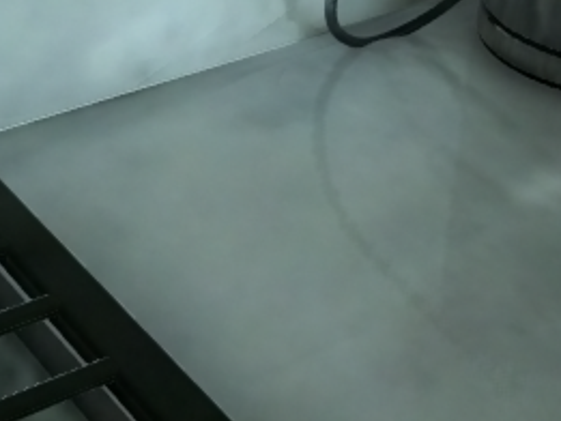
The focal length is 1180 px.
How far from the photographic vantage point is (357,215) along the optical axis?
494 millimetres

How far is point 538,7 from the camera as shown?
585mm

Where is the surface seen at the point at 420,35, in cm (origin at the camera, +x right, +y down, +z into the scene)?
(7.1, -9.1, 63.8)

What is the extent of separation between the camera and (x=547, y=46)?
1.929 ft

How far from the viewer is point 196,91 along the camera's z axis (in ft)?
1.885

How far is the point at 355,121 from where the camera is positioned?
55.9 centimetres

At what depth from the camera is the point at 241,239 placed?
47.5cm

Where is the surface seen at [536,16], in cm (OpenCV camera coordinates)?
(11.9, -9.1, 58.7)

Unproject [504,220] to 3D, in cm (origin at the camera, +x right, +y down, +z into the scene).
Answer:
(9.0, 0.5, 49.8)

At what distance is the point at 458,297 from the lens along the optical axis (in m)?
0.453

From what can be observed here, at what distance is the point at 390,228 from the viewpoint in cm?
48.8

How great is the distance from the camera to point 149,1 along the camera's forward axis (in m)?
0.552
